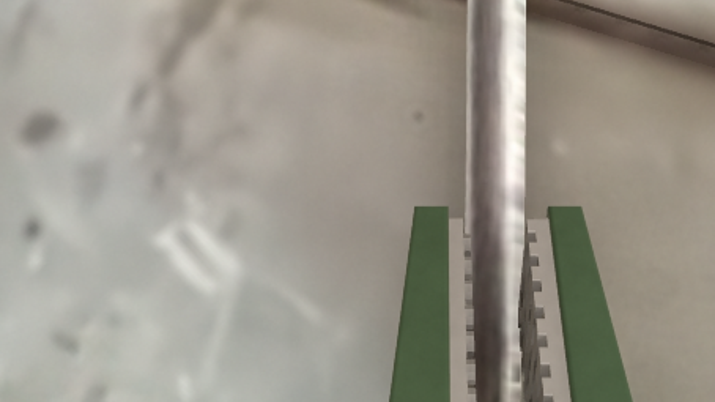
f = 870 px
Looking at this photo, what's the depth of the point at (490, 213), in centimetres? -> The depth is 13.1 centimetres.
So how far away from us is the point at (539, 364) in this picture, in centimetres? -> It's about 10.3 centimetres away.
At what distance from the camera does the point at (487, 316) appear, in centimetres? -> It's roughly 13.1 centimetres from the lens.
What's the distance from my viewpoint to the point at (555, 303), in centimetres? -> Roughly 10.8 centimetres from the viewpoint.
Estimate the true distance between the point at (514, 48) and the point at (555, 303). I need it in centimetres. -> I get 4.2 centimetres.
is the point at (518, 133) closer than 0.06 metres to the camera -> no
